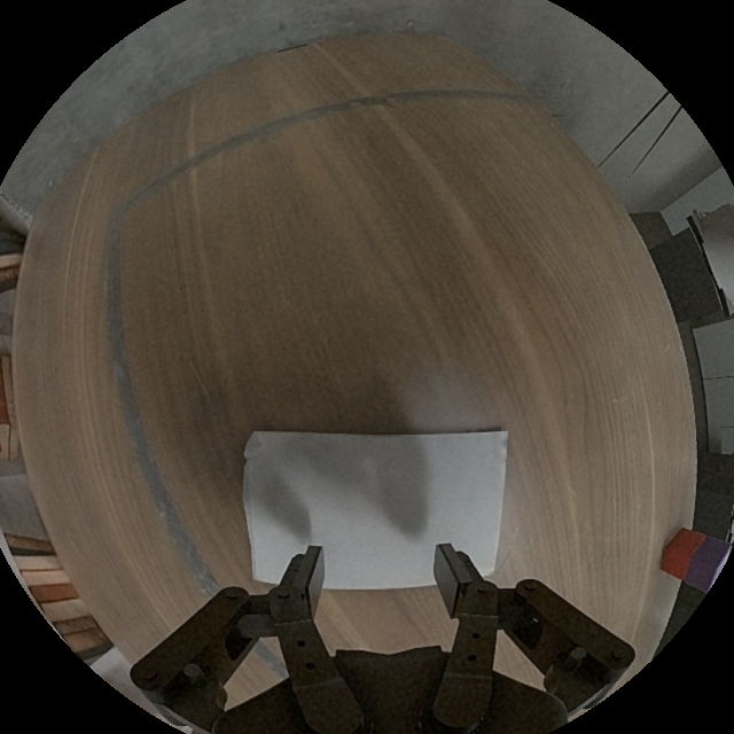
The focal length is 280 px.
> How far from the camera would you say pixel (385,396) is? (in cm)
around 15.1 cm
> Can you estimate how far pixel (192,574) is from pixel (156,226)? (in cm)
around 26.6 cm
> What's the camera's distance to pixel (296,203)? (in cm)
around 16.3 cm
